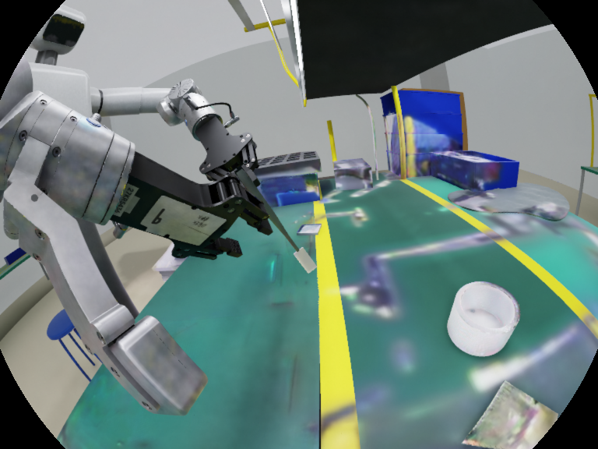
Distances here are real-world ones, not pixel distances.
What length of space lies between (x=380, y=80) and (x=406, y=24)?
53.2 centimetres

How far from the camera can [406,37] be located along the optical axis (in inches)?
12.26

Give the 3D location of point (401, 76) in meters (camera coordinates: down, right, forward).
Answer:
(-0.549, 0.379, 0.638)

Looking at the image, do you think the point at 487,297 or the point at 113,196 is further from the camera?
the point at 487,297

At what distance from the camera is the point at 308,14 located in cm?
23.4

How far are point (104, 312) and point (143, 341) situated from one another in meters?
0.02

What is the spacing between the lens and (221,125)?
0.31 metres

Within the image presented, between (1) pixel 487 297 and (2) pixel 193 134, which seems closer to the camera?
(1) pixel 487 297

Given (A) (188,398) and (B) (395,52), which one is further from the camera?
(B) (395,52)

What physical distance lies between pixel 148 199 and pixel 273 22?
1230mm

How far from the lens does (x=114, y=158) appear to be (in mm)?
87

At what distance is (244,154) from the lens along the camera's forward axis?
0.29m

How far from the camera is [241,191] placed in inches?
6.79

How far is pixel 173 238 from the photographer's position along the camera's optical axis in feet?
0.53

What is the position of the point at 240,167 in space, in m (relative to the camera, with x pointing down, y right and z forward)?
(-0.114, -0.118, 0.426)

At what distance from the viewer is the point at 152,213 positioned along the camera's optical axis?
13.0 cm

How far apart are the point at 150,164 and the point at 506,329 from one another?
0.37 meters
